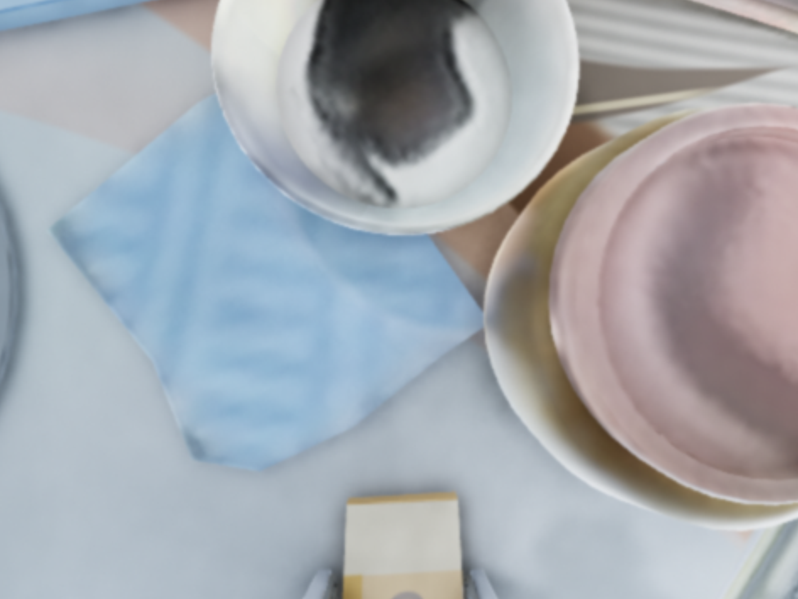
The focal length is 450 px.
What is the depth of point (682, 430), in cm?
10.8
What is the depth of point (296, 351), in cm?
17.3
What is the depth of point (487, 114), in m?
0.15
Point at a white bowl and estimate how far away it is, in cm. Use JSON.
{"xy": [428, 19], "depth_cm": 15.8}
